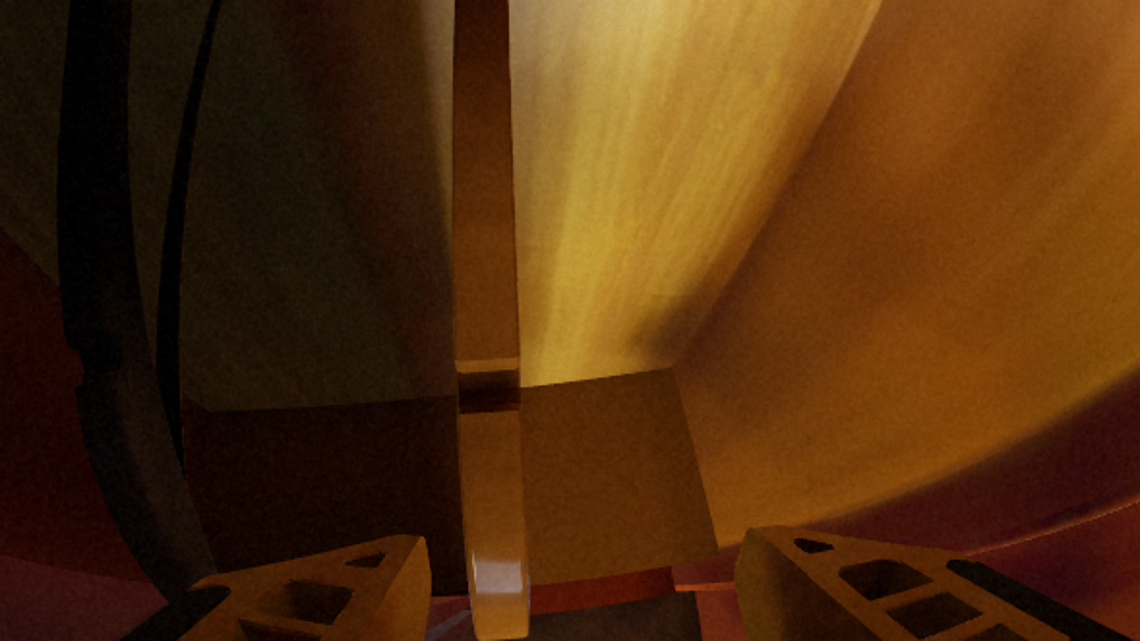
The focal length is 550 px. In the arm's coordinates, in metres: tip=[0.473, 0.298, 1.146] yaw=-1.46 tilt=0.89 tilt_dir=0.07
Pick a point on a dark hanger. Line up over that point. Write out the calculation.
Dark hanger: pixel (122, 428)
Spot straight below the gripper: (511, 583)
Offset right in the image ≈ -0.104 m
Offset up in the image ≈ 0.019 m
Image right, in the arm's axes = (cos(yaw), sin(yaw)) = (cos(-1.46), sin(-1.46)) = (0.111, -0.994)
Image up, in the arm's axes = (-sin(yaw), cos(yaw)) = (0.994, 0.111)
Move = offset right × image right + offset up × image up = -0.104 × (0.111, -0.994) + 0.019 × (0.994, 0.111) = (0.007, 0.105) m
Target = tip + move = (0.473, 0.298) + (0.007, 0.105) = (0.480, 0.403) m
Distance to move = √(0.007² + 0.105²) = 0.105 m
Lined up to begin with (within 0.02 m)? 0.105 ≥ 0.02, so no
